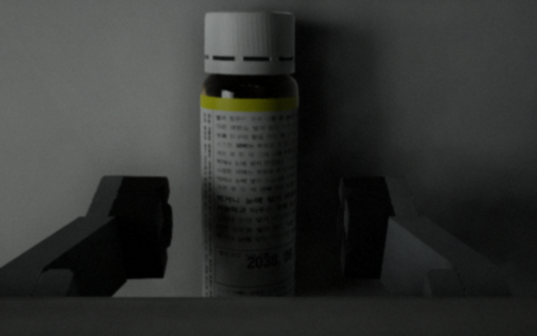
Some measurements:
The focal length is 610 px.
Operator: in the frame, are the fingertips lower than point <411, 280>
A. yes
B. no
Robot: B. no
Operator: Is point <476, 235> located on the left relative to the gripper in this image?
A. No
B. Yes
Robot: A. No
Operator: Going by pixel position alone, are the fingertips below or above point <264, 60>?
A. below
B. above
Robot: A. below
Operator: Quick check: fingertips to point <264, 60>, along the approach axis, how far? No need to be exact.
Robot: 1 centimetre.
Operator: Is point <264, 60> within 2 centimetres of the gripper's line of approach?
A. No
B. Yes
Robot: A. No
